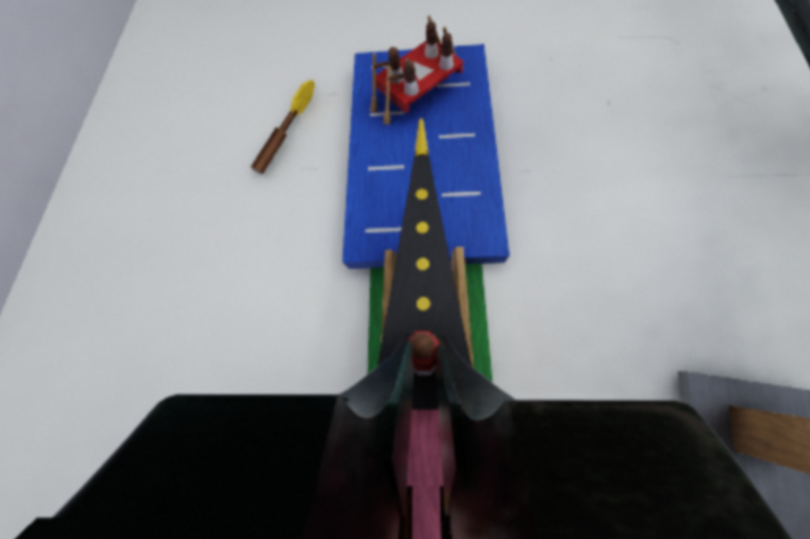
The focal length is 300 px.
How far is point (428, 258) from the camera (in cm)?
16.2
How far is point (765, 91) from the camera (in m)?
0.268
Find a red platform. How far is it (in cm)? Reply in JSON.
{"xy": [412, 77], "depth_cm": 22.3}
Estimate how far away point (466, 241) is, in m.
0.220
